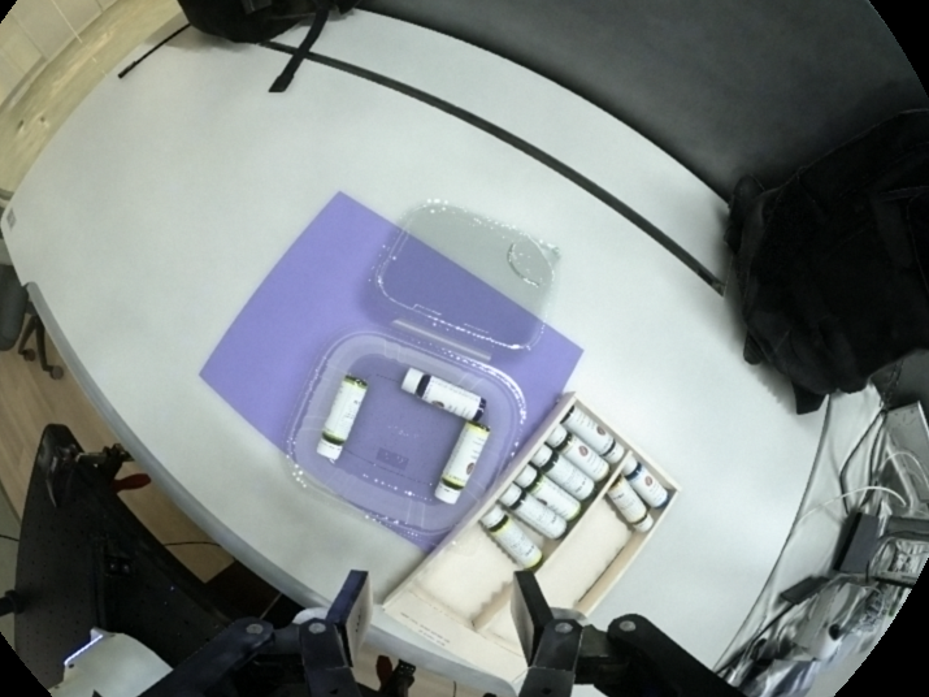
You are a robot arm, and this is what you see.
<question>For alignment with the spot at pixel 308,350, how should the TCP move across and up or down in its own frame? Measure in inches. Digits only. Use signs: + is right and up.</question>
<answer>-5.3, 4.1</answer>
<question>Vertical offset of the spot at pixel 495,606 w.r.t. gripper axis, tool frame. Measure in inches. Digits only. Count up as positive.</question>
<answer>-6.1</answer>
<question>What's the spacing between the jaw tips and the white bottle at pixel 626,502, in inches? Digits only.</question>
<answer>10.9</answer>
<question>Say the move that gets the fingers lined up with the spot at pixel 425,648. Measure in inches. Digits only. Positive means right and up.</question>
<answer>-0.7, -8.6</answer>
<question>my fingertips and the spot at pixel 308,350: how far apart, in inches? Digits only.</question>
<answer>10.9</answer>
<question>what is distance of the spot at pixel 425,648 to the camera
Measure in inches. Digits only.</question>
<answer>11.5</answer>
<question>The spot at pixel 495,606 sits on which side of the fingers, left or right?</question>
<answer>right</answer>
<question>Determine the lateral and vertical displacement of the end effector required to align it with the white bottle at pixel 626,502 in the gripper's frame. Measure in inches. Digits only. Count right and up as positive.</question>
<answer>7.4, -2.1</answer>
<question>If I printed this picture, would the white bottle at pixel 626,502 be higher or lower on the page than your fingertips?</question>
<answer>higher</answer>
